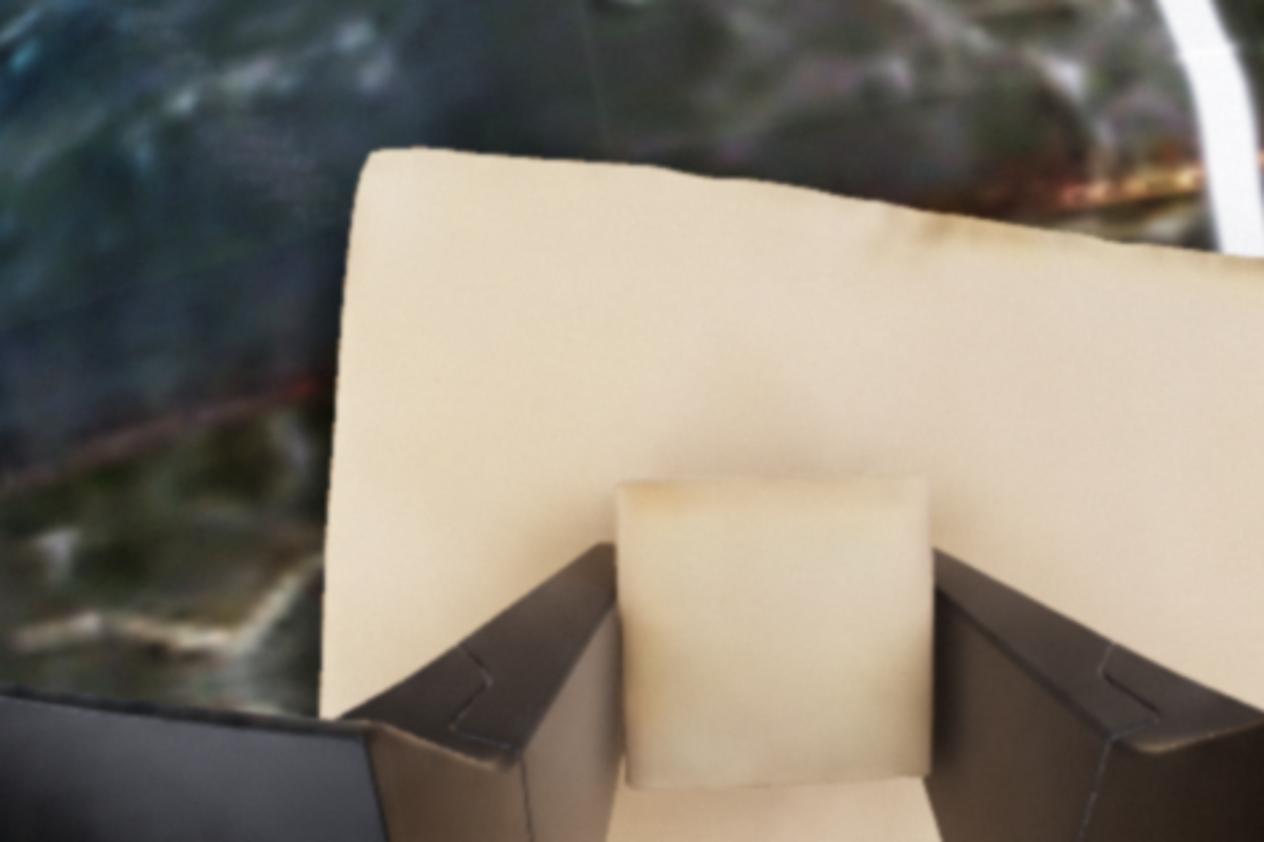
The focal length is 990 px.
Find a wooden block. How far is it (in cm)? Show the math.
Location: (799, 578)
Edges: (620, 635), (933, 625)
Apparent span = √((933 - 620)² + (635 - 625)²) = 313 px
Real span ≈ 3.0 cm
Distance from the camera = focal length × real span / apparent span = 990 × 3.0 / 313 = 9.5 cm
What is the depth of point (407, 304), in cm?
12.1
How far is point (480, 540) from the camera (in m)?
0.122
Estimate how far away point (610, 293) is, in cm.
12.4
